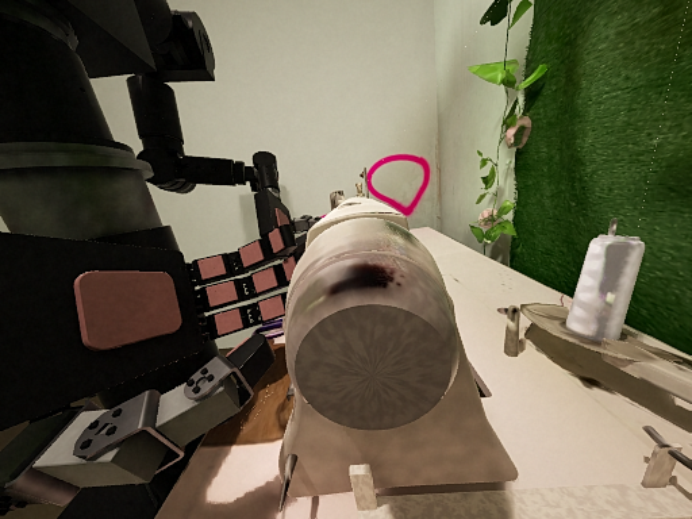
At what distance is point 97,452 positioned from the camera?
10.6cm

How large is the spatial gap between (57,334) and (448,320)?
0.222 meters

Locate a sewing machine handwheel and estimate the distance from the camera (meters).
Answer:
(393, 364), 0.083 meters

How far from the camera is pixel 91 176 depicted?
0.899ft

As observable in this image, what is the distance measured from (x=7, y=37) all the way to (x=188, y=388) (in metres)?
0.429

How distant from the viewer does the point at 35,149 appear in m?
0.244

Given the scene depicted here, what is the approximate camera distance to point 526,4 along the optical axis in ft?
1.492

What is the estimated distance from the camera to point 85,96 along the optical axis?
0.288 meters

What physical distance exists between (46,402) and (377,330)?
7.47 inches

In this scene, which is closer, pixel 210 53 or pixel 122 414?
pixel 122 414

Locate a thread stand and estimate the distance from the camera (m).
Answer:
[654, 361], 0.187 m

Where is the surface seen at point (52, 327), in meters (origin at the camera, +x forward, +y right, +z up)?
(0.131, -0.178, -0.041)

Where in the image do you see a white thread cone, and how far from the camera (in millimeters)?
[598, 318], 227 millimeters

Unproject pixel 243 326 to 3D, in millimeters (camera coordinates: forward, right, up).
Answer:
(258, -121, -80)

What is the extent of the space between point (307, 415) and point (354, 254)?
0.127 m

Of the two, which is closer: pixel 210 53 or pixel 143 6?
pixel 143 6

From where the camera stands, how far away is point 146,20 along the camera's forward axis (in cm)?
48.0

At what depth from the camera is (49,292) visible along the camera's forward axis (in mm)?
135

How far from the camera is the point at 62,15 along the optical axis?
27.4 centimetres
